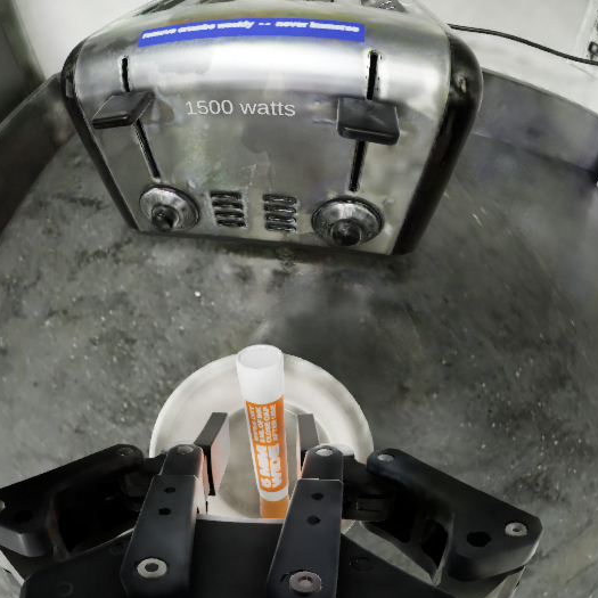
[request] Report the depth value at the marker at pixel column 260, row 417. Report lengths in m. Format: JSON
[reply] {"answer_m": 0.131}
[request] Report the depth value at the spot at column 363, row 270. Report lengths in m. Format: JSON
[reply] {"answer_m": 0.275}
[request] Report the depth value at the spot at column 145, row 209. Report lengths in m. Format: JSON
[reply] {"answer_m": 0.238}
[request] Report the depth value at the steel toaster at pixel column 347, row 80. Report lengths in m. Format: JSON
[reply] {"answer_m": 0.143}
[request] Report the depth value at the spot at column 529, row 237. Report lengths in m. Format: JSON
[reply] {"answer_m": 0.303}
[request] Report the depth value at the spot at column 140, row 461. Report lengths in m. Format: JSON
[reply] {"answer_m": 0.087}
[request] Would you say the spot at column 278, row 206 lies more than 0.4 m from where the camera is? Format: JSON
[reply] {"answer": false}
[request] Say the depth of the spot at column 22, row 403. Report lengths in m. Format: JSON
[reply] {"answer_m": 0.205}
